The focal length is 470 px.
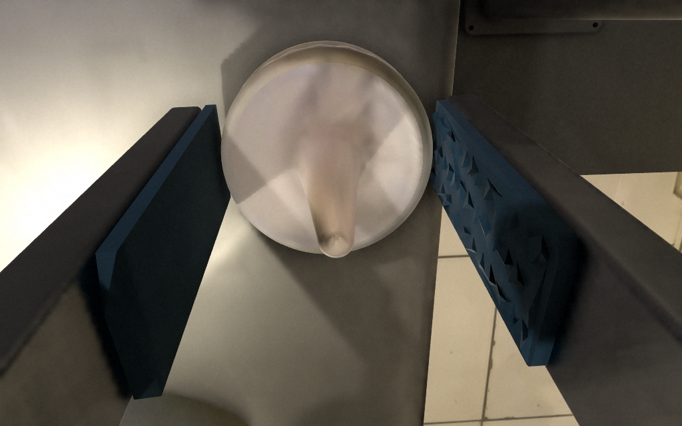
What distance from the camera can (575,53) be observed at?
61.4 cm

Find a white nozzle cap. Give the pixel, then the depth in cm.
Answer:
(363, 128), 8.7 cm

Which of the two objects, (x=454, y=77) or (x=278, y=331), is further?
(x=454, y=77)

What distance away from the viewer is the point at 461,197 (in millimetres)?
76

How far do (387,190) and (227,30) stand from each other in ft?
0.161

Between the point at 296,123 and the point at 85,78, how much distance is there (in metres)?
0.053

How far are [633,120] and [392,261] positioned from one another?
676 millimetres

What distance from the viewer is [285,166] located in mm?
89

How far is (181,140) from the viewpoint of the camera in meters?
0.072

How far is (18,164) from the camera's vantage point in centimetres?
10.9

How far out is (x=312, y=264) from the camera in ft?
0.403

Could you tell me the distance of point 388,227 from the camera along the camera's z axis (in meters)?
0.096

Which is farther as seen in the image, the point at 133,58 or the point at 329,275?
the point at 329,275

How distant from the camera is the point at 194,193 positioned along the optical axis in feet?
0.237

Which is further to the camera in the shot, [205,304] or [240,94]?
[205,304]

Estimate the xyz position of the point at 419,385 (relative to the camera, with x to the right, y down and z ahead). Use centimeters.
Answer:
(2.4, 5.2, 14.1)

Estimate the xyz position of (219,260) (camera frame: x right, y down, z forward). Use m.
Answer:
(-0.032, 0.012, 0.121)

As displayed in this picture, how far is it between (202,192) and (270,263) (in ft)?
0.160
